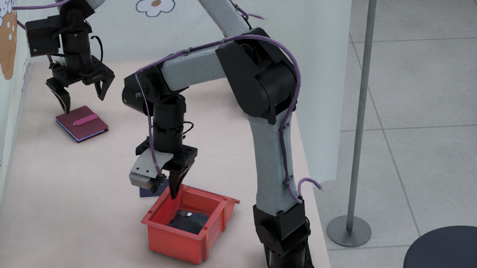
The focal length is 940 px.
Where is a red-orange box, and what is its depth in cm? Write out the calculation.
Location: (200, 244)
Edges: (149, 210), (220, 233)
Size in pixels = √((220 − 149)² + (233 − 210)²) = 75 px
True size ≈ 15.0 cm
Distance = focal length × true size / size in pixels = 940 × 15.0 / 75 = 188.0 cm
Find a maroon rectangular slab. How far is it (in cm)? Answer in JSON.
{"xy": [78, 127], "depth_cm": 209.8}
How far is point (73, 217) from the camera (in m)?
1.879
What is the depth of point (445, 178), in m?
3.150
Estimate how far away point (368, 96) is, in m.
3.538
